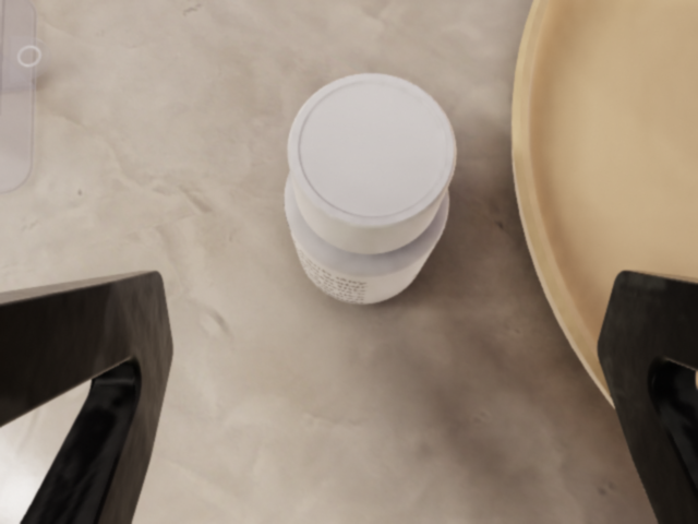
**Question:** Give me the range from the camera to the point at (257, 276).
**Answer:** The point at (257, 276) sits 146 millimetres from the camera.

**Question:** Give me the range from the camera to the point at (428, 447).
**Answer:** The point at (428, 447) sits 137 millimetres from the camera.

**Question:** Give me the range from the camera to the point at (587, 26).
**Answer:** The point at (587, 26) sits 156 millimetres from the camera.

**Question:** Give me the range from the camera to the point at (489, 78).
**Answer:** The point at (489, 78) sits 160 millimetres from the camera.

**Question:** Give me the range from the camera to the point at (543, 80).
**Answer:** The point at (543, 80) sits 149 millimetres from the camera.

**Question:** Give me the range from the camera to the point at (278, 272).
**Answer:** The point at (278, 272) sits 147 millimetres from the camera.

